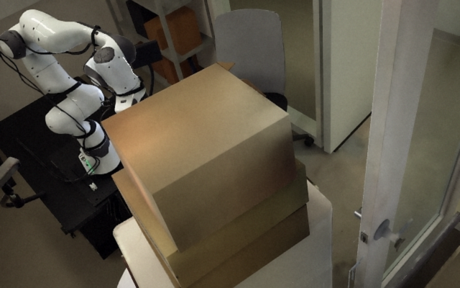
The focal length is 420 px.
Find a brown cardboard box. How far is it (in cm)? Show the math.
Location: (236, 153)
Endpoints: (137, 189), (272, 102)
Size in the image = sqrt((272 - 137)^2 + (189 - 102)^2) = 161 px
Actual size ≈ 27.6 cm
Depth = focal length * actual size / size in the image = 420 * 27.6 / 161 = 72.0 cm
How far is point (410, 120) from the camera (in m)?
1.222
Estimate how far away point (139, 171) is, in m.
0.661
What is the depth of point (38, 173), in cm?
205.8
